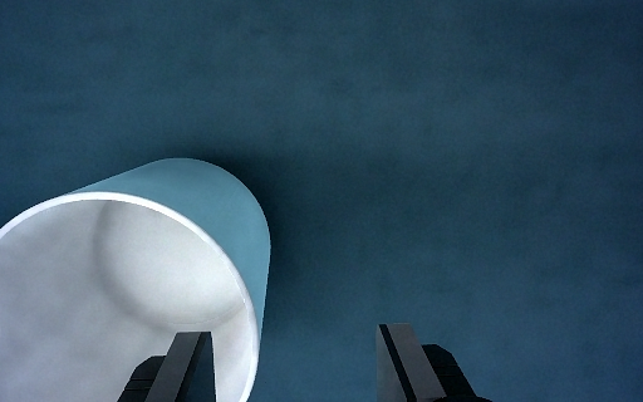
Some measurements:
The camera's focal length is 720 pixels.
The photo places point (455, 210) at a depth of 11.3 inches.
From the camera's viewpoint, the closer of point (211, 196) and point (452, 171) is point (211, 196).
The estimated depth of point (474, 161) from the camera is 11.1 inches.
